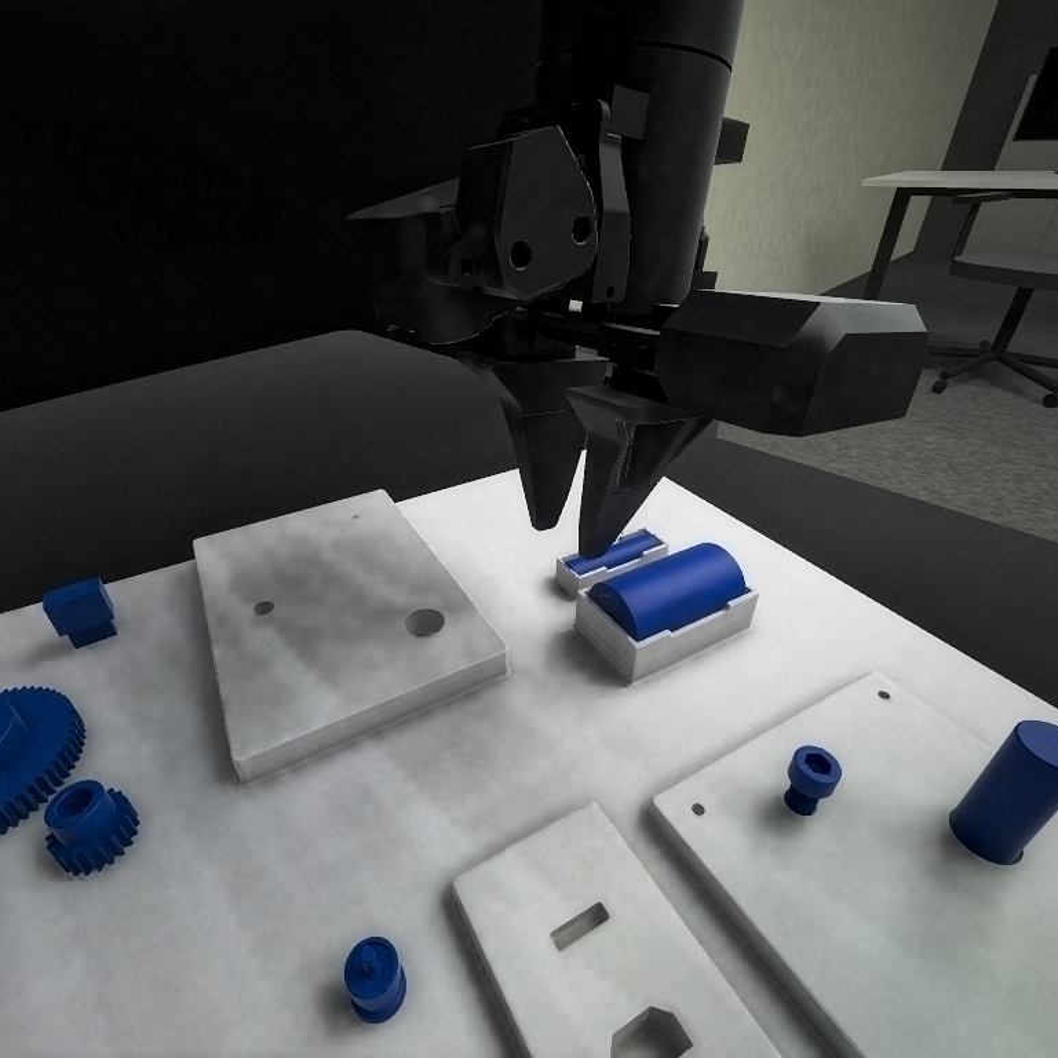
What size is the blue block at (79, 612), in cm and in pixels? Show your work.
True span: about 2.8 cm
Endpoints: (70, 585), (90, 644)
Span in the image = sqrt((90 - 70)^2 + (644 - 585)^2) = 62 px
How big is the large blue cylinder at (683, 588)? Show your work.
True span: about 6.0 cm
Endpoints: (609, 617), (739, 567)
Span in the image = sqrt((739 - 609)^2 + (617 - 567)^2) = 139 px
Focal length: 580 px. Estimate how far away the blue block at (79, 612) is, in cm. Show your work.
Depth = focal length * true span / span in the image = 580 * 2.8 / 62 = 26.2 cm
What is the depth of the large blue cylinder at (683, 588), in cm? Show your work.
Depth = focal length * true span / span in the image = 580 * 6.0 / 139 = 25.0 cm
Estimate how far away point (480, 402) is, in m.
0.503
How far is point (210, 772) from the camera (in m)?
0.204
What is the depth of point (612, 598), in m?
0.231
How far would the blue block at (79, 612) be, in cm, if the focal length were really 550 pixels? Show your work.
Depth = focal length * true span / span in the image = 550 * 2.8 / 62 = 24.8 cm
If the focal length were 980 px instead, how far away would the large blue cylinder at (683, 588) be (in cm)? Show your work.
Depth = focal length * true span / span in the image = 980 * 6.0 / 139 = 42.3 cm
